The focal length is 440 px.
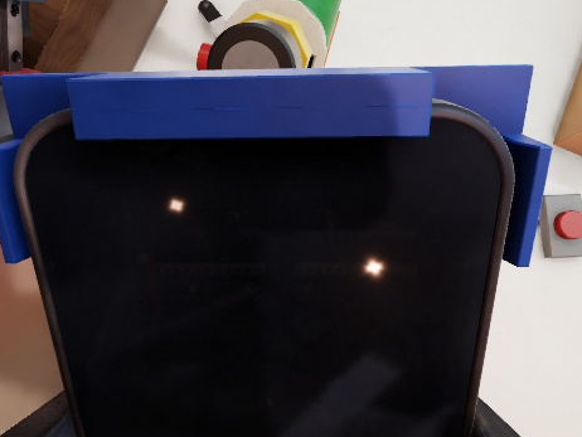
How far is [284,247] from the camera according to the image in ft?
0.24

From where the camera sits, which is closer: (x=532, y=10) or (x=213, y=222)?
(x=213, y=222)

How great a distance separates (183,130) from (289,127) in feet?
0.05

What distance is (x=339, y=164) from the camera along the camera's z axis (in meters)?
0.07

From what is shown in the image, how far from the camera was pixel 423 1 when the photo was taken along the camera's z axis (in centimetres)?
40.7

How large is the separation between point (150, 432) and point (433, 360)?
58 mm

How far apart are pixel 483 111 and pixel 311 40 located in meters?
0.11

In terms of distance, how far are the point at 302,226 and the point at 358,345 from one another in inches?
0.99

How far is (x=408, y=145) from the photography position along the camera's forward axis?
0.218 ft

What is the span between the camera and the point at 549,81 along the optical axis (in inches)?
15.98

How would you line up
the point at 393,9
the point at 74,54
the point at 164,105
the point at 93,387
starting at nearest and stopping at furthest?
the point at 164,105
the point at 93,387
the point at 74,54
the point at 393,9

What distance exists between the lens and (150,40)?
387 millimetres

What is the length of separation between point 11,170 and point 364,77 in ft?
0.20

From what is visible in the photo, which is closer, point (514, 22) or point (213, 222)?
point (213, 222)

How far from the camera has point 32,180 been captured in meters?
0.07

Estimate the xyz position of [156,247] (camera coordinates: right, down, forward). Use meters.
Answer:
(-0.023, 0.005, 0.074)

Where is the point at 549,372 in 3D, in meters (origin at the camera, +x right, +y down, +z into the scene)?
(0.216, 0.128, 0.377)

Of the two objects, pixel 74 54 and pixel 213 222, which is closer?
pixel 213 222

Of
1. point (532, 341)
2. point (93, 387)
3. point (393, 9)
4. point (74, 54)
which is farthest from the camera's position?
point (393, 9)

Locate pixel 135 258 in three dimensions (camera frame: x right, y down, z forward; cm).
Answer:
(-2.7, 0.7, 7.5)

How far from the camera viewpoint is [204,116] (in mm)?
61

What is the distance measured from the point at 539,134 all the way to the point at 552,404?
9.09 inches

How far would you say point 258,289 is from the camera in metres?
0.08
